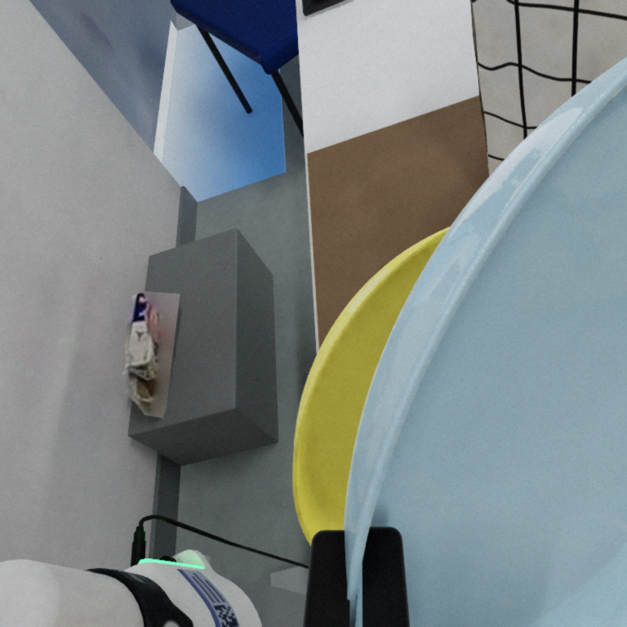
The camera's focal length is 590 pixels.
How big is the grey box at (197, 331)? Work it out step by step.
True size: about 53.1 cm
Edges: (194, 241), (202, 461)
Size in pixels = sqrt((202 - 194)^2 + (461 - 241)^2) = 220 px
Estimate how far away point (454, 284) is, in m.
0.07
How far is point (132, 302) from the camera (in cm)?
123.6
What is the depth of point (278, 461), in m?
1.31
